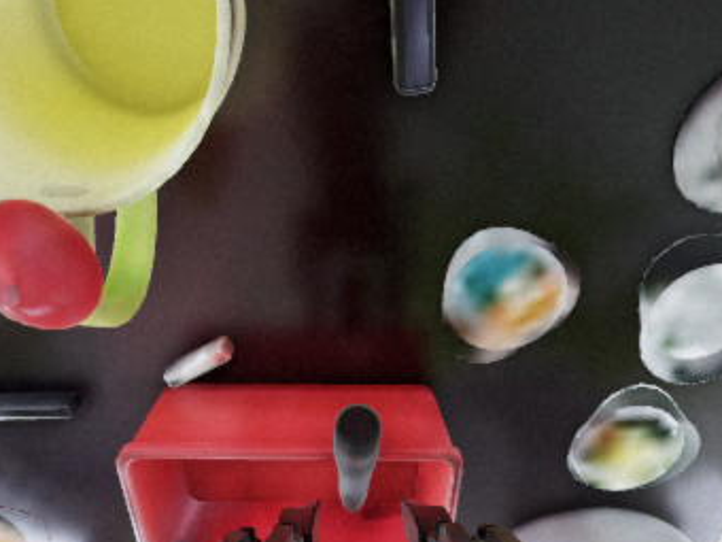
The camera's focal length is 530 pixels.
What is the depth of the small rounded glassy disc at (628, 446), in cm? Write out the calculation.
True size ≈ 6.3 cm
Edges: (583, 483), (677, 408)
Apparent size = √((677 − 583)² + (483 − 408)²) = 120 px
Depth = focal length × true size / apparent size = 530 × 6.3 / 120 = 27.8 cm
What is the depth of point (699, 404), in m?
0.275
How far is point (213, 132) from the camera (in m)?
0.210
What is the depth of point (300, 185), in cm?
22.0
